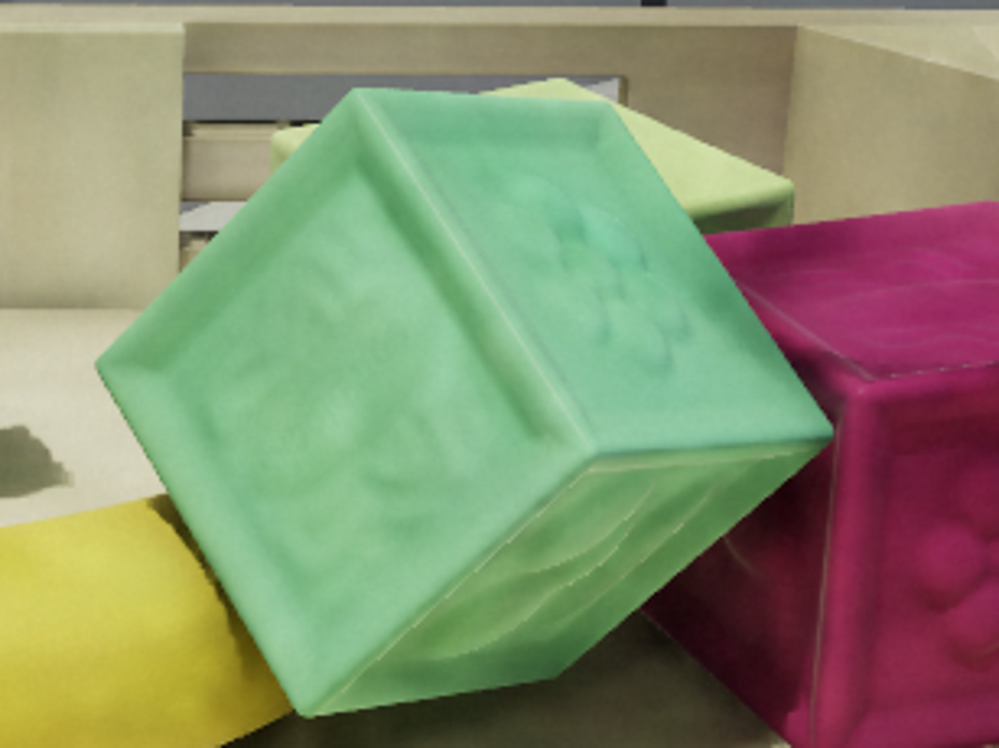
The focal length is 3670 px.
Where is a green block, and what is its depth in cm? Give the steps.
Position in the image: (418, 473)
Edges: (205, 553), (689, 221)
Size in pixels = √((689 − 205)² + (553 − 221)²) = 587 px
Real size ≈ 7.4 cm
Depth = focal length × real size / size in pixels = 3670 × 7.4 / 587 = 46.3 cm
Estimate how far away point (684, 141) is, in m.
0.52
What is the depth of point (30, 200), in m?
0.59
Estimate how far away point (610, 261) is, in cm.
44.2
